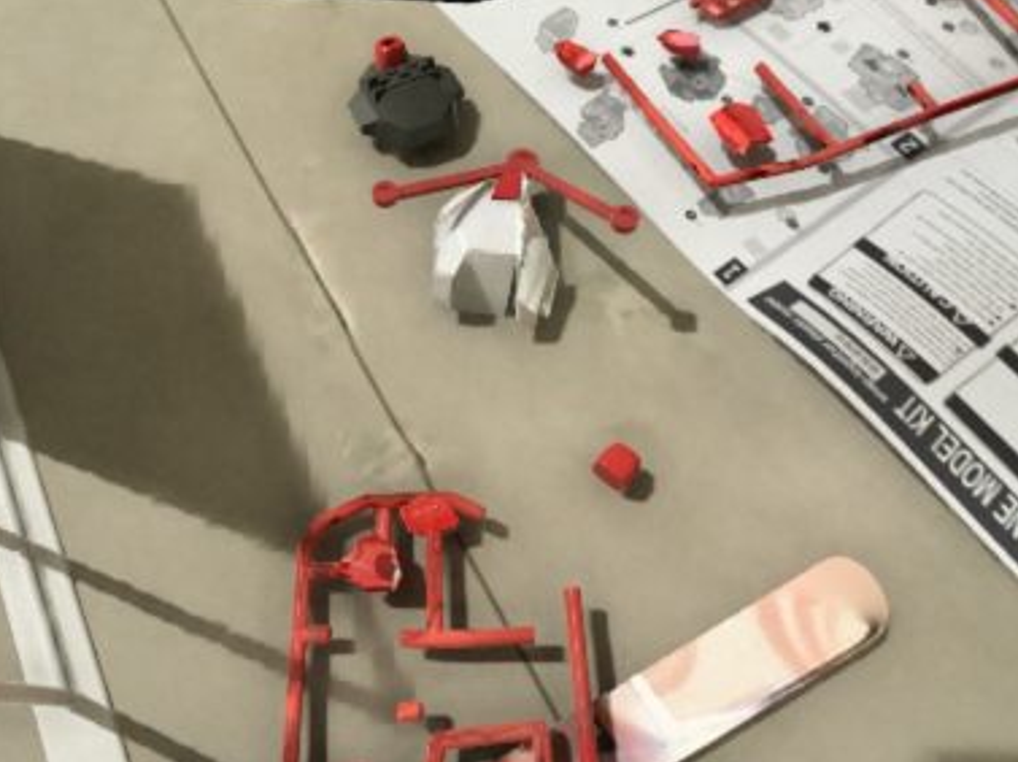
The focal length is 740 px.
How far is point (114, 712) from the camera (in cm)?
12.6
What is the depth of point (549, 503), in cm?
14.2
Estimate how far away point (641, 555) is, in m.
0.137
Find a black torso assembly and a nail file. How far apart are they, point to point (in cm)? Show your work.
Black torso assembly: at (422, 93), depth ≈ 17.1 cm
Nail file: at (833, 590), depth ≈ 13.1 cm
Offset across the image ≈ 12.8 cm
Depth offset = 17.1 − 13.1 = 4.0 cm
Distance = √(offset across the image² + depth offset²) = √(12.8² + 4.0²) = 13.4 cm
